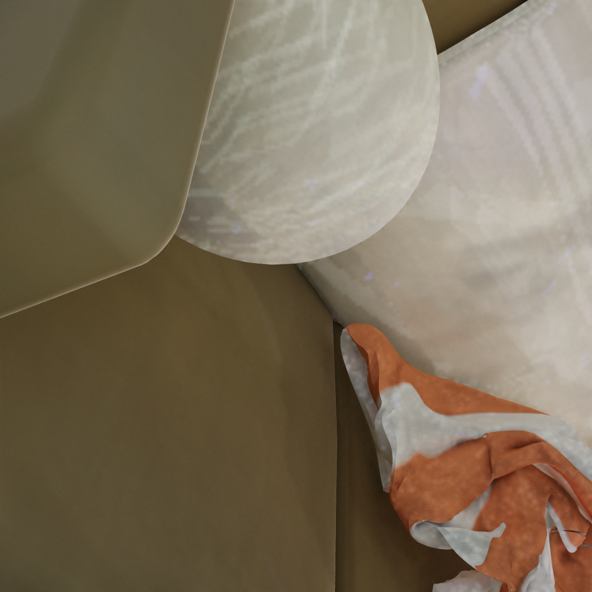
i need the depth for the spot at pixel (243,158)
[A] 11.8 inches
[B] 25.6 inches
B

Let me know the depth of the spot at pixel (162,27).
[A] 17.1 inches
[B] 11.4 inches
A

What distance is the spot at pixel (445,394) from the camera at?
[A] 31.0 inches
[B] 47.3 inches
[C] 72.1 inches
B

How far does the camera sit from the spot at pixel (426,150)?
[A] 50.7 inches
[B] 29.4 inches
B

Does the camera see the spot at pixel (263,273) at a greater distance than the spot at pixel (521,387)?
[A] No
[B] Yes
A

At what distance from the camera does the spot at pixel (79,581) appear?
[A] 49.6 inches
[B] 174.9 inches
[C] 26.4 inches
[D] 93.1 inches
C

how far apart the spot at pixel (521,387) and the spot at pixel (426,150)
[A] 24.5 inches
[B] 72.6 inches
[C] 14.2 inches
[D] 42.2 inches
A

